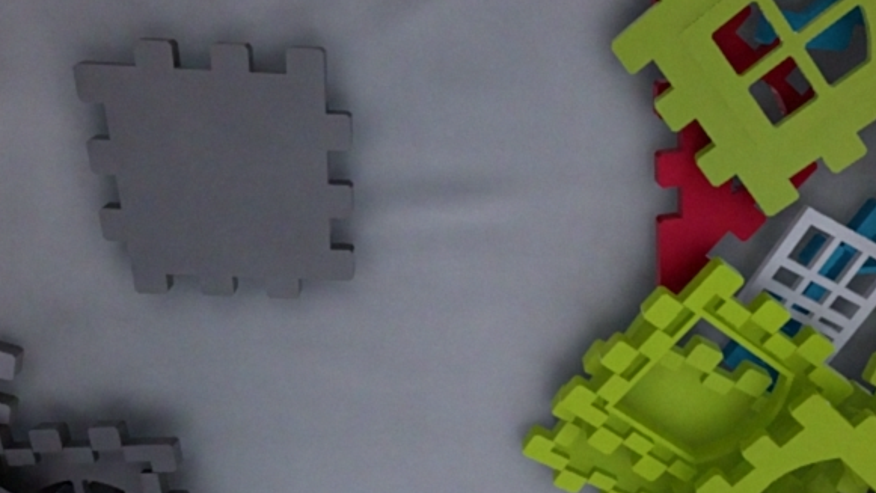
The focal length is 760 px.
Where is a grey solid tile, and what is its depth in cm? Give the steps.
Position in the image: (251, 150)
Endpoints: (211, 45), (216, 295)
Apparent size = √((216 − 211)² + (295 − 45)²) = 250 px
Actual size ≈ 5.2 cm
Depth = focal length × actual size ÷ apparent size = 760 × 5.2 ÷ 250 = 15.8 cm
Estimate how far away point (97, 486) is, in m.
0.192
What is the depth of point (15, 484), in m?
0.186
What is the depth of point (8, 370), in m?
0.177
